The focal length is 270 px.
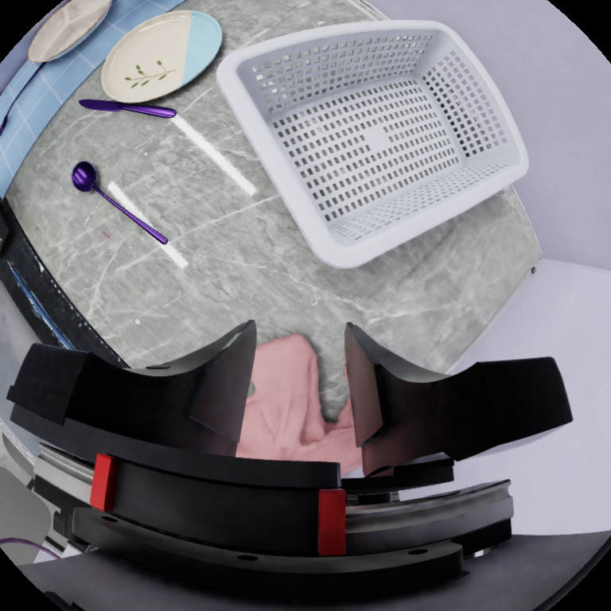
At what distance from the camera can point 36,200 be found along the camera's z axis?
0.268 metres

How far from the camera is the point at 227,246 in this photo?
339 mm

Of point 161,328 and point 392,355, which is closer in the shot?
point 392,355

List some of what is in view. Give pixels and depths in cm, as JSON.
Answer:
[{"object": "purple knife", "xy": [91, 103], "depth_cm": 24.7}, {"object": "plastic basket", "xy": [235, 79], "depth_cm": 19.3}, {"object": "purple spoon", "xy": [84, 170], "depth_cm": 27.6}]

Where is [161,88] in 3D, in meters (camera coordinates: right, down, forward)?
(-0.214, -0.321, 0.264)

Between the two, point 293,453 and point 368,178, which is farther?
point 293,453

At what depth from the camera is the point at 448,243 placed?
0.378m

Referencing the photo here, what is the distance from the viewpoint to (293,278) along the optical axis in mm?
360

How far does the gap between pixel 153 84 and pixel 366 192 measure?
0.369 m

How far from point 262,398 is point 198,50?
21.63 inches

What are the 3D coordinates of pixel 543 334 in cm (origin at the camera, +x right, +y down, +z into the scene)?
(42.0, 5.1, 34.0)

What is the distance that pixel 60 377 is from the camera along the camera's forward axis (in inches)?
1.16

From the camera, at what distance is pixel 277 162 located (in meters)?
0.219

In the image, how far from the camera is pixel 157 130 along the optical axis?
0.937ft

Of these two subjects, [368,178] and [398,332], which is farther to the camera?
[398,332]

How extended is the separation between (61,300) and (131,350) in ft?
0.522

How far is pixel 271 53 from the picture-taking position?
19.4cm

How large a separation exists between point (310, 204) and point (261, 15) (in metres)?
0.397
